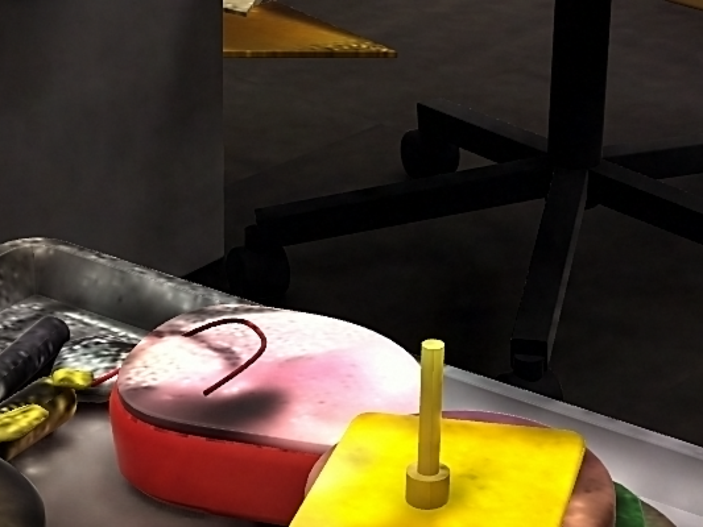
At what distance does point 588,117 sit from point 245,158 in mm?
509

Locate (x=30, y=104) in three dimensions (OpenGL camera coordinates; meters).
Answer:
(-0.281, 0.139, -2.320)

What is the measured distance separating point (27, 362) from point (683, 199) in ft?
5.372

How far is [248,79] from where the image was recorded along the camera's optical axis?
306.9cm

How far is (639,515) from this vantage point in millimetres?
754

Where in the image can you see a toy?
(422, 489)

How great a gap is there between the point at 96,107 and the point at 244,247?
21.0 centimetres

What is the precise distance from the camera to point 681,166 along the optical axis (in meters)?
2.599

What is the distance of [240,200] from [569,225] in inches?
18.16

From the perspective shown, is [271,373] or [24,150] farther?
[24,150]

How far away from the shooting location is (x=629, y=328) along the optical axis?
8.121ft

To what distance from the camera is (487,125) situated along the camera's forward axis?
264.3 cm

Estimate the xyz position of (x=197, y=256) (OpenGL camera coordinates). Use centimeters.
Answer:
(-15.0, 0.7, -257.0)

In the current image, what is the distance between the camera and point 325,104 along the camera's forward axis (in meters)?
2.998

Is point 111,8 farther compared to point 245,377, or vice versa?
point 111,8

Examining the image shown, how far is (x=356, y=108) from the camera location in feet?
9.806

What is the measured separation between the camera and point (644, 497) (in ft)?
2.700

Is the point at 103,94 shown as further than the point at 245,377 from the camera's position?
Yes

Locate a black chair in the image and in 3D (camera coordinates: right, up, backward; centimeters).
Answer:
[529, 156], at (17.2, 10.4, -255.4)
